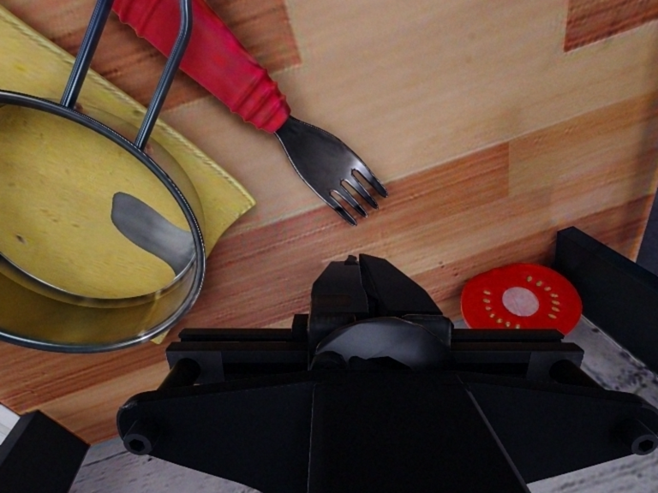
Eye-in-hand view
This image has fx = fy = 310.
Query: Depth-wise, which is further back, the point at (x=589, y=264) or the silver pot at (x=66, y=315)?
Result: the point at (x=589, y=264)
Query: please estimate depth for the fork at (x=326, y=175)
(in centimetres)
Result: approx. 14.3 centimetres
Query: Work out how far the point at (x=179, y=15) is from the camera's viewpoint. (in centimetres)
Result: approx. 9.6 centimetres
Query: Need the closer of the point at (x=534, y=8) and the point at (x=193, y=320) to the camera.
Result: the point at (x=534, y=8)
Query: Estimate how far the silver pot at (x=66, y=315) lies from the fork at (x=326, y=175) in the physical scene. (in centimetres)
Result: approx. 13.1 centimetres
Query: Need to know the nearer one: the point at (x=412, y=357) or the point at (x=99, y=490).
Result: the point at (x=412, y=357)
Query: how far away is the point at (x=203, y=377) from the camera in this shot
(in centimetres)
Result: approx. 7.7 centimetres
